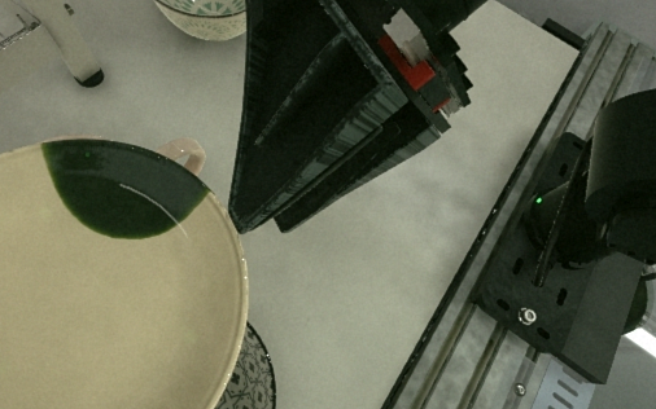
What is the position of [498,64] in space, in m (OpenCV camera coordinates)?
(0.188, -0.156, 0.437)

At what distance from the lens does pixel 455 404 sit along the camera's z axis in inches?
11.95

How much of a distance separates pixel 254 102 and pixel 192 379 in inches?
4.38

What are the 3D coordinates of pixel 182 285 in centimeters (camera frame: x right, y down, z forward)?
(-6.5, 3.6, 17.8)

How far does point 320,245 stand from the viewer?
0.33m

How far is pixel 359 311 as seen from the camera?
1.042 ft

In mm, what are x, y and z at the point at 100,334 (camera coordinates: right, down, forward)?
(-95, 54, 167)

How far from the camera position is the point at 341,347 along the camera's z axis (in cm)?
30.6

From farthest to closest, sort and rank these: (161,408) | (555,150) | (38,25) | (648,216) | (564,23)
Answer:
(564,23)
(555,150)
(38,25)
(648,216)
(161,408)

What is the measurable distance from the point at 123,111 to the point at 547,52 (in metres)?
0.46

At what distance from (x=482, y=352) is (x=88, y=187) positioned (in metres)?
0.30

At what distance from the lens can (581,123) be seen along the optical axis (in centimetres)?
42.2

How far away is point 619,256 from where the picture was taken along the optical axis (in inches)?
13.83

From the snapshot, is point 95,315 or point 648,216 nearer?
point 95,315

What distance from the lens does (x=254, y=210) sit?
0.15 meters

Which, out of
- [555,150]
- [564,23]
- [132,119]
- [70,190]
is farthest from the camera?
[564,23]

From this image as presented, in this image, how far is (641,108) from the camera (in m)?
0.23

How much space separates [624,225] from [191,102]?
338 millimetres

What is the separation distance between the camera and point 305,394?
291mm

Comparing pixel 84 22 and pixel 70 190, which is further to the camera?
pixel 84 22

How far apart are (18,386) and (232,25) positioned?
11.58 inches

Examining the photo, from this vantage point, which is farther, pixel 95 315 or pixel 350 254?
pixel 350 254

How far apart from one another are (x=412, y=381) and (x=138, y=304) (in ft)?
0.70
